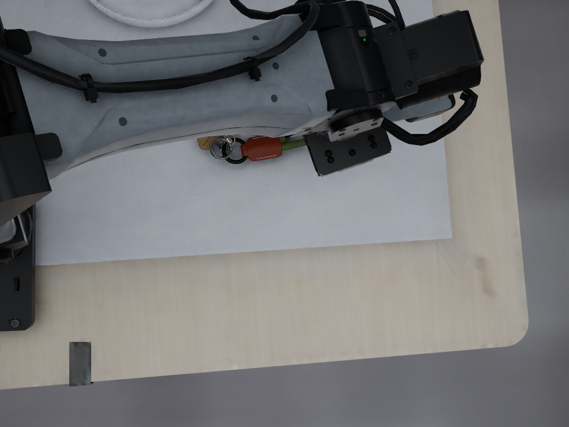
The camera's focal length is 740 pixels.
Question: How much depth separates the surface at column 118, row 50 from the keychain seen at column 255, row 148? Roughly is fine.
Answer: 0.39 metres

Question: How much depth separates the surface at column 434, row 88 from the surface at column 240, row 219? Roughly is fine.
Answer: 0.22 metres

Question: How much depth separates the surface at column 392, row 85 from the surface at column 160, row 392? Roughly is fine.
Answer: 0.86 metres

